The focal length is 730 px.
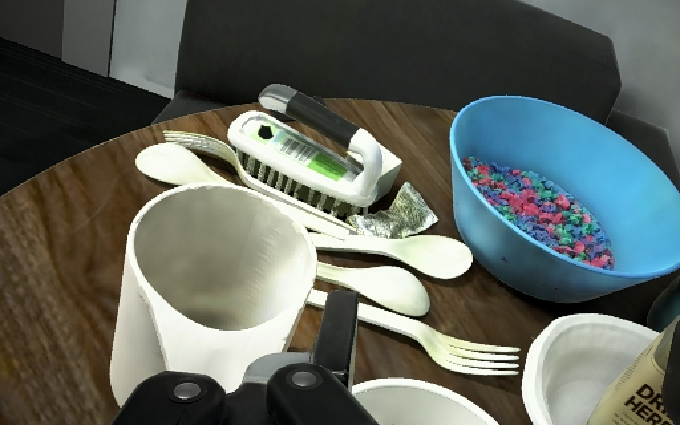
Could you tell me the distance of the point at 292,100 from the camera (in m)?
0.454

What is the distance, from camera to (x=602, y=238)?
1.728 feet

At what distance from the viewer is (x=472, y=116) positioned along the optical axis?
517mm

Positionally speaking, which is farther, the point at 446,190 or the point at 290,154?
the point at 446,190

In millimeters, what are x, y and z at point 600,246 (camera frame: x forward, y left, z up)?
(520, -187, -24)

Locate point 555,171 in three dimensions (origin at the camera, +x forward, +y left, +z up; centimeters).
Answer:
(56.3, -16.7, 3.1)

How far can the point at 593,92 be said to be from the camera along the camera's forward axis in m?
1.539

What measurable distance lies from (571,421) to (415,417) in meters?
0.186

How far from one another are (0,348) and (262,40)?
4.191 feet

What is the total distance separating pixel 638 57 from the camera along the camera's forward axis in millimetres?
1861

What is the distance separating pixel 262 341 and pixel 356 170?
0.221 meters

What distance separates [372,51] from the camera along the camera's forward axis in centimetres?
154.0

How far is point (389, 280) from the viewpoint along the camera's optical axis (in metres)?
0.445

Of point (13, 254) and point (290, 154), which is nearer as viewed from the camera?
point (13, 254)

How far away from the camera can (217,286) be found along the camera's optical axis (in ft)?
1.221

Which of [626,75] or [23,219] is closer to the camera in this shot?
[23,219]

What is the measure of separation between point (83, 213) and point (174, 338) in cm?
18.8

